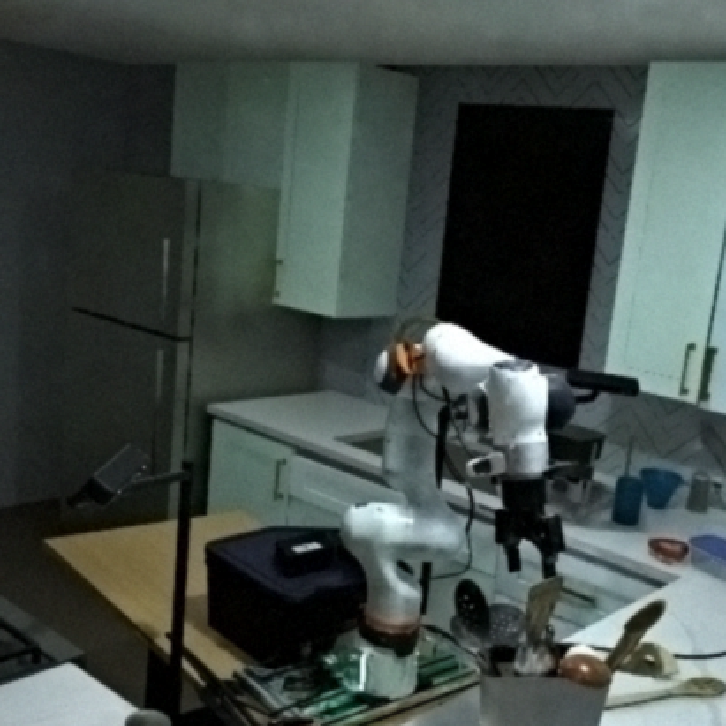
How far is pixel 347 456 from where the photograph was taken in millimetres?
3111

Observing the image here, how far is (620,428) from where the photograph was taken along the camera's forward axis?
10.160 ft

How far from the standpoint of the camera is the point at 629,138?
301.7cm

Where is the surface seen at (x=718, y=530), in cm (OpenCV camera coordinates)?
(103.9, 49.1, 265.6)

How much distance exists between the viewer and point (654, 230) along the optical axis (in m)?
2.63

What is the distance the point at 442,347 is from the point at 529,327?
160.4 centimetres

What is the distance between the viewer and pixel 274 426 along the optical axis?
11.130ft

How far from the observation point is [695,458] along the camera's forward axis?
9.556 ft

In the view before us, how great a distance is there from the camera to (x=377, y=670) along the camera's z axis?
1.91 meters

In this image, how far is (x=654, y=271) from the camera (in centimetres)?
263.7

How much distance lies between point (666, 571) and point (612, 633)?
44.8cm

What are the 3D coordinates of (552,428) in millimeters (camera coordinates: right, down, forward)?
(322, 111, 1565)

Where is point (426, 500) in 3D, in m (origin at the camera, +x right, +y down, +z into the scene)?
(0.133, 0.279, 1.891)

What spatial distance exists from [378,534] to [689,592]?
844 mm

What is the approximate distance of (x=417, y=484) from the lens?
74.84 inches
